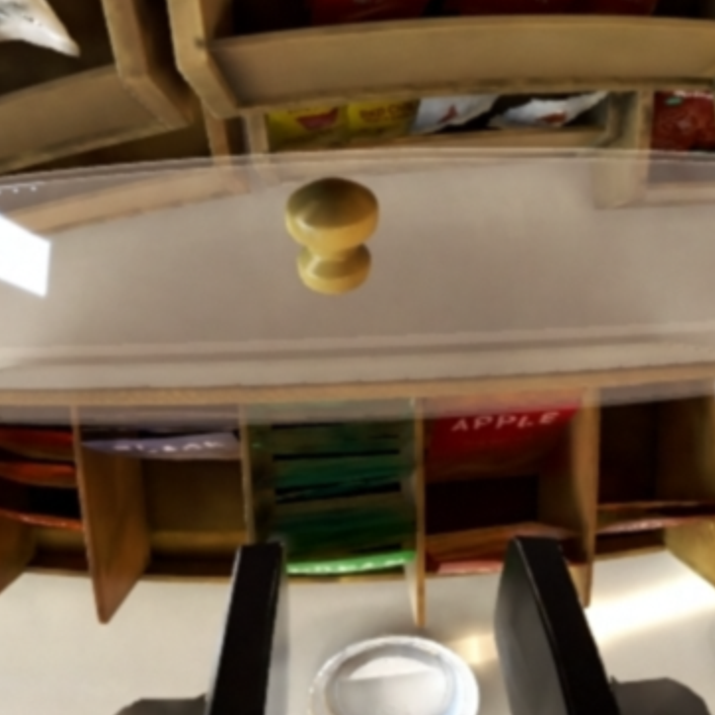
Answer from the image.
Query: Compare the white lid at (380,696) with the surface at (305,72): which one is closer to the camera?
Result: the surface at (305,72)
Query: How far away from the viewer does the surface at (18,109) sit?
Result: Estimated at 14.7 centimetres.
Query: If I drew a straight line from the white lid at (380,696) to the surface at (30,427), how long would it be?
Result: It's about 24.5 centimetres.
